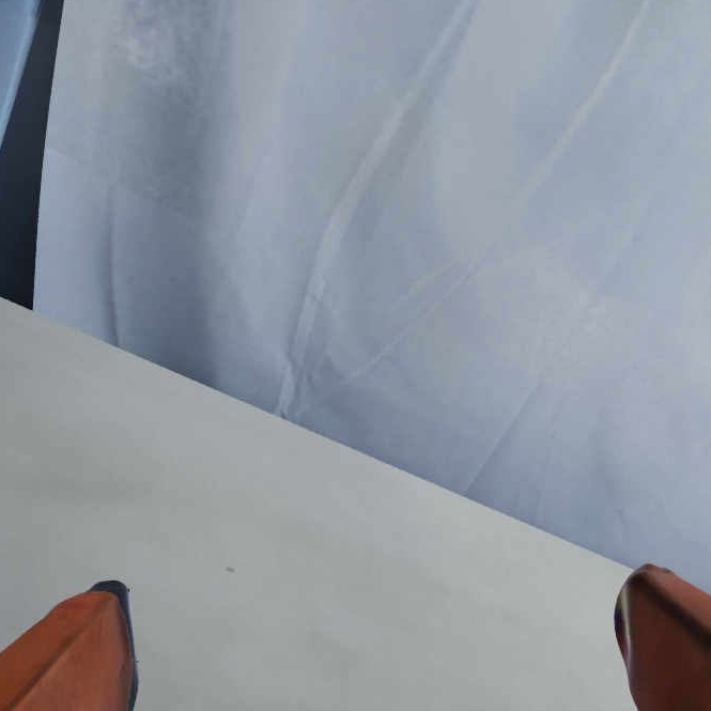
Now find how far the point at (395, 694) is from the point at (41, 356).
(A) 0.253 meters
(B) 0.397 meters
(C) 0.161 meters
(D) 0.102 meters
Answer: (B) 0.397 meters
Now find how far the point at (346, 691) is from the point at (176, 604).
(A) 0.273 meters
(B) 0.082 meters
(C) 0.182 meters
(D) 0.122 meters
Answer: (D) 0.122 meters
Now find how far the point at (304, 453) is from the point at (158, 557).
(A) 1.197 meters
(B) 0.680 meters
(C) 0.220 meters
(D) 0.387 meters
Answer: (C) 0.220 meters
I want to know how far the point at (158, 557) is from the camera.
(A) 0.440 meters
(B) 0.265 meters
Answer: (A) 0.440 meters
From the camera, how far is the point at (346, 691)?
(A) 4.097 meters
(B) 1.921 meters
(C) 0.422 meters
(D) 0.901 meters
Answer: (C) 0.422 meters
Check which of the point at (220, 552) and the point at (41, 356) is farther from the camera.
(A) the point at (220, 552)
(B) the point at (41, 356)
Answer: (B) the point at (41, 356)
